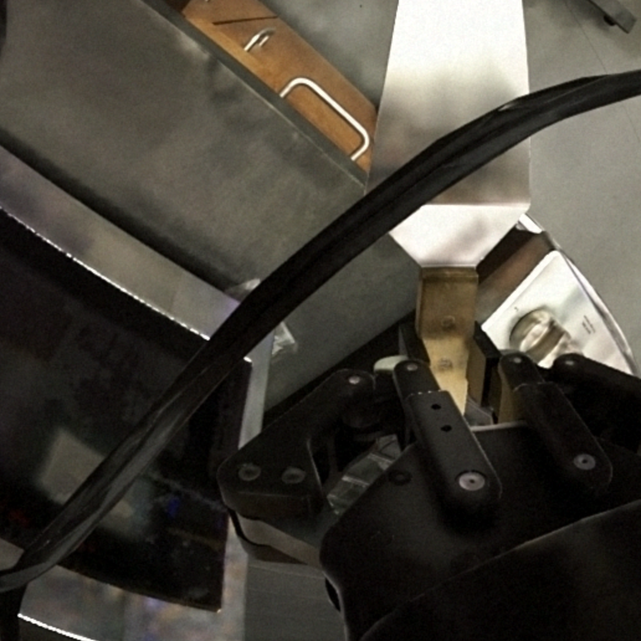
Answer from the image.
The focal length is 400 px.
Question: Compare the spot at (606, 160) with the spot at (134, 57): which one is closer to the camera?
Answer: the spot at (134, 57)

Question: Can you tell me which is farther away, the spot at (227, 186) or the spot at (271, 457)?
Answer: the spot at (227, 186)

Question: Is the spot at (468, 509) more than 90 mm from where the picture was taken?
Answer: no

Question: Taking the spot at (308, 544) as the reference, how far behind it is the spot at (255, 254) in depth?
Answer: about 280 mm

